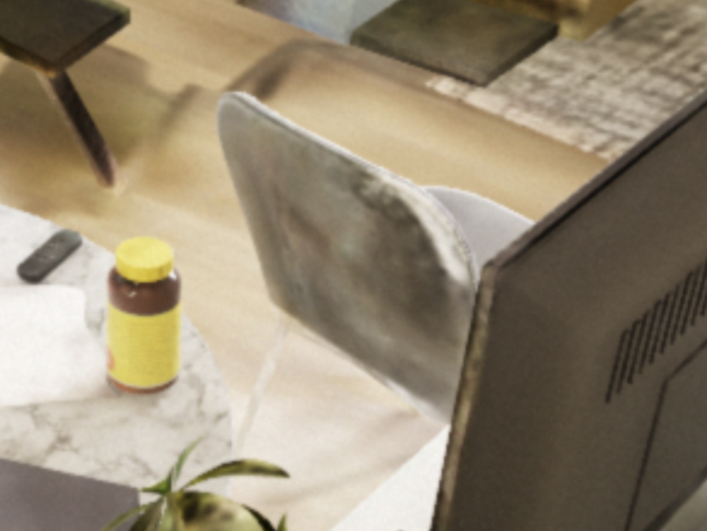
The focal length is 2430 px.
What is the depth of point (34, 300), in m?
2.753
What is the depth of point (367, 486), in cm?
367.3
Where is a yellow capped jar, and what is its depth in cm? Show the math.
Pixel: (155, 339)
Edge pixels: (106, 330), (180, 330)
Span in pixels = 180 − 106 = 74 px
True span ≈ 7.8 cm
Depth = focal length × true span / span in pixels = 2430 × 7.8 / 74 = 256.1 cm
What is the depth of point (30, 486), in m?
2.417
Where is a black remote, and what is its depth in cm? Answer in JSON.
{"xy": [42, 257], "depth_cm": 280.4}
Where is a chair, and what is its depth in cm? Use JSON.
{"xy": [360, 259], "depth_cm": 301.5}
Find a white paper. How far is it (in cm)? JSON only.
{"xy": [22, 329], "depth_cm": 270.3}
